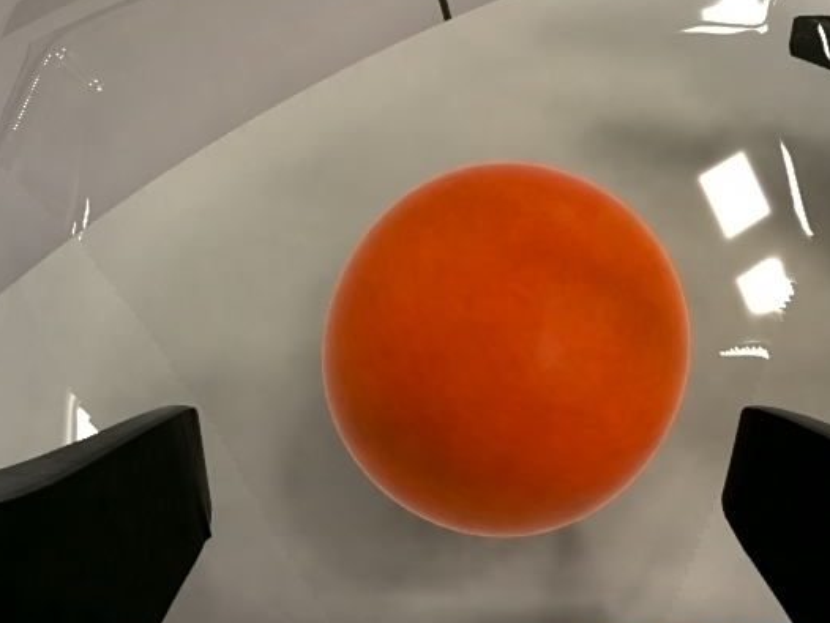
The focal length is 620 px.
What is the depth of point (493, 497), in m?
0.10
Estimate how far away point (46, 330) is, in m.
0.26
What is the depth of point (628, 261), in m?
0.10
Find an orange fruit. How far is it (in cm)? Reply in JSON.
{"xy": [456, 368], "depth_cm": 9.4}
